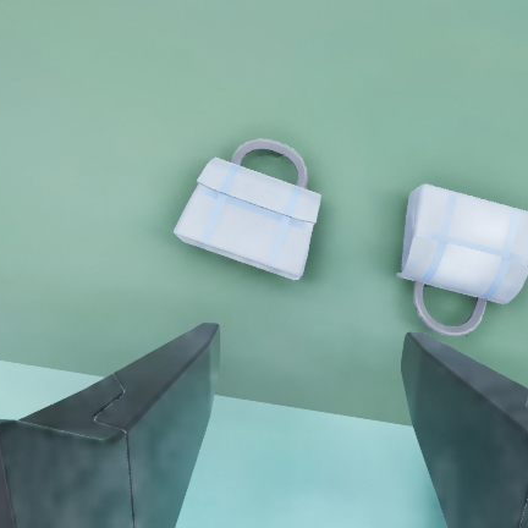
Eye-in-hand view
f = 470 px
> For the purse seen at (455, 252), is its width over 3 centimetres? (yes/no)
Yes.
> Quick one: depth of the purse seen at (455, 252)? Reply in plain English.
Roughly 16.2 centimetres.
